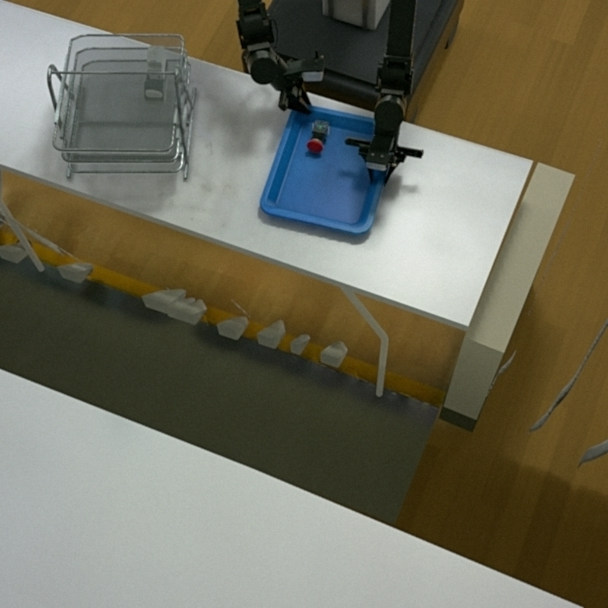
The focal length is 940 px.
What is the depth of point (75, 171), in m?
2.089
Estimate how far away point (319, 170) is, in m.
2.138
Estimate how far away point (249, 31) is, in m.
2.018
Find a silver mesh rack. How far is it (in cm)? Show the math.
Pixel: (138, 133)
Edges: (120, 173), (122, 33)
Size in the image = sqrt((122 - 120)^2 + (173 - 33)^2) = 140 px
Physical size ≈ 31.9 cm
Distance = focal length * physical size / size in the image = 940 * 31.9 / 140 = 214.2 cm
